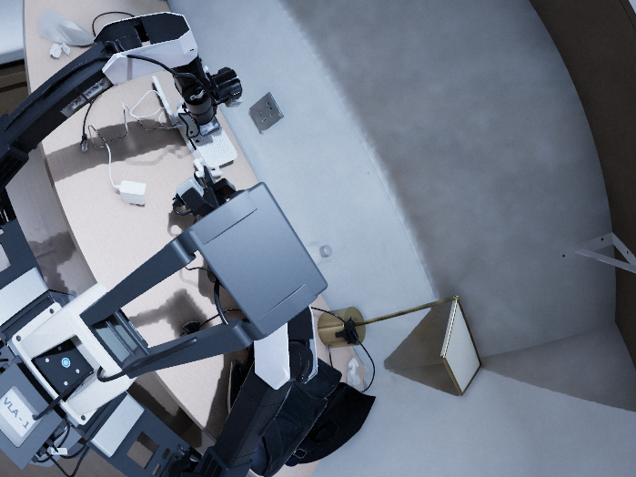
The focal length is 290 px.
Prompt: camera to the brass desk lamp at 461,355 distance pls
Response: 663 millimeters

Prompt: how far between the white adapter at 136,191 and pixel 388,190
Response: 576 millimeters

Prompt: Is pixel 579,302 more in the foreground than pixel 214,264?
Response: No

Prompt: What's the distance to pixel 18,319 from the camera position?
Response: 305 millimeters

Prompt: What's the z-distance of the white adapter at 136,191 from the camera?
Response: 499 millimeters

